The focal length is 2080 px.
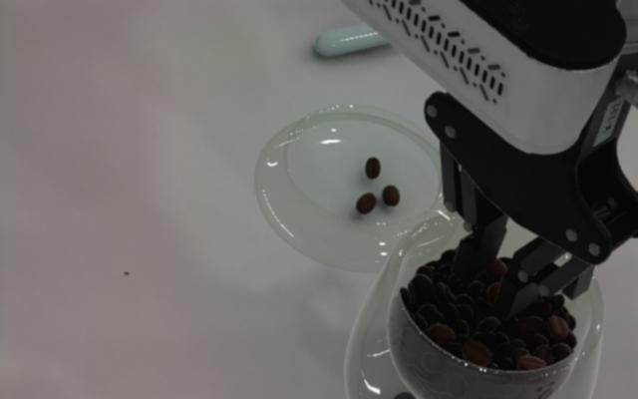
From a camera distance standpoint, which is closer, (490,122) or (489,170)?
(490,122)

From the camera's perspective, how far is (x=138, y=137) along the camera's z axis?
915 millimetres

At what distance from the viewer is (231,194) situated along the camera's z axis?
901mm

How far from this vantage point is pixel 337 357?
850mm

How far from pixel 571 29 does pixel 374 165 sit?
1.153 feet

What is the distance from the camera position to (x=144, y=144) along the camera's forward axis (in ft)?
2.995

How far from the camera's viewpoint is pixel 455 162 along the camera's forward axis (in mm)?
765

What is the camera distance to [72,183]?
890 mm

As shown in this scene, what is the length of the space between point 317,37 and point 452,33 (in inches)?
15.16

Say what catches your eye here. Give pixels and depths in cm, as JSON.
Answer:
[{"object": "spoon", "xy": [348, 37], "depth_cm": 96.6}, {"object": "bean", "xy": [447, 333], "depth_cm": 78.1}]

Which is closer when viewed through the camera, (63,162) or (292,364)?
(292,364)

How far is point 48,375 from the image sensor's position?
2.689 ft

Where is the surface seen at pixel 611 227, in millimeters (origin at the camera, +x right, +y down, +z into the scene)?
(101, 10, 721)

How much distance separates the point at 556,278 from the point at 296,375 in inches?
5.42

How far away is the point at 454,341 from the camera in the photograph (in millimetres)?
786

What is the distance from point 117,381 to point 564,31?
0.318 metres

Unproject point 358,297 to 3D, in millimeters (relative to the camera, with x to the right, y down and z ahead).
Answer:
(17, 41, 873)

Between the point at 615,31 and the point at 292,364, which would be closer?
the point at 615,31
